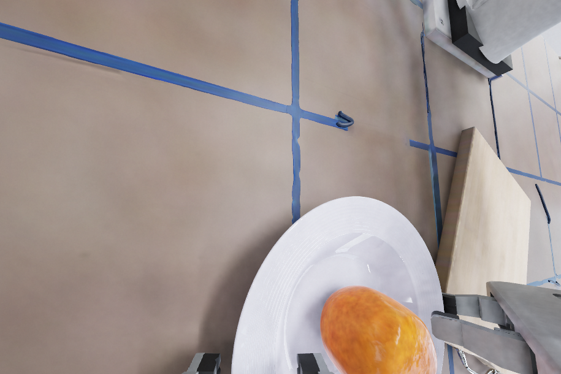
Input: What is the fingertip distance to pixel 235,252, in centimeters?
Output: ~7.1 cm
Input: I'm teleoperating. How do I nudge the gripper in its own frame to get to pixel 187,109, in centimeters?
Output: Left 5.6 cm, up 17.5 cm, forward 1.2 cm
